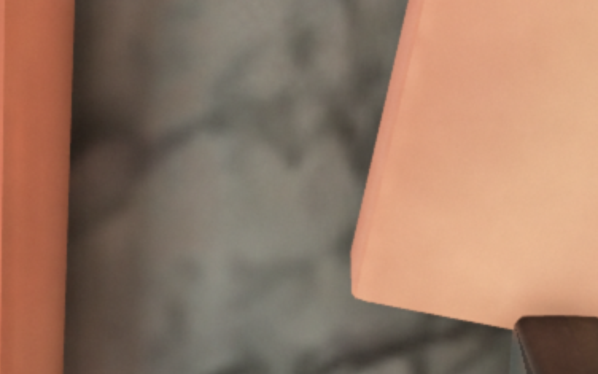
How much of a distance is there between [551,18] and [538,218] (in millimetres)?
28

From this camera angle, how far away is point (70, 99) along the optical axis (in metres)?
0.176

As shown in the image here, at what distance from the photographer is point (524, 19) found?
5.94 inches

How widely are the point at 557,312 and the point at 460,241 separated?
18mm

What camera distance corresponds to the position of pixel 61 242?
18.0cm

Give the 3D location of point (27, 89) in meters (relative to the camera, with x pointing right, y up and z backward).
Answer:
(-0.034, 0.012, -0.149)

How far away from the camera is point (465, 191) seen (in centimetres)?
15.9

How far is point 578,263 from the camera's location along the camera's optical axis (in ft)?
0.530

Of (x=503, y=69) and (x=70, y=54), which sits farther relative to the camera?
(x=70, y=54)

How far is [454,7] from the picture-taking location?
15.1 centimetres

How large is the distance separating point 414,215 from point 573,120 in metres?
0.025

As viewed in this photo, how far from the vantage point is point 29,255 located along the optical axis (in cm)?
15.9

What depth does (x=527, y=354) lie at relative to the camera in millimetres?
154

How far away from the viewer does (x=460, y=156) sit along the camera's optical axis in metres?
0.157

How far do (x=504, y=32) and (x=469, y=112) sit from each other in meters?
0.012

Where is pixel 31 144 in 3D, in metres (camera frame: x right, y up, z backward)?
(-0.035, 0.006, -0.154)

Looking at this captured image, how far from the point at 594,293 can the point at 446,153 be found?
0.030 metres

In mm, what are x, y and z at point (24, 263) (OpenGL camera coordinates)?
(-36, -10, -157)
